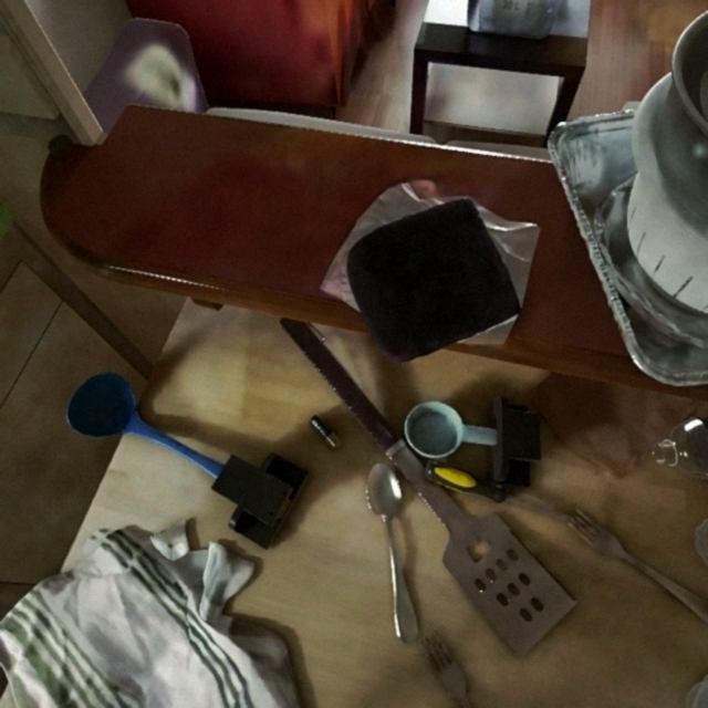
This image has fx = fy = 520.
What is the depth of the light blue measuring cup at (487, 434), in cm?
61.0
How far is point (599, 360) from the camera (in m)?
0.527
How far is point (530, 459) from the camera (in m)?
0.597
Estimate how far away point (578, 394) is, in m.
0.671
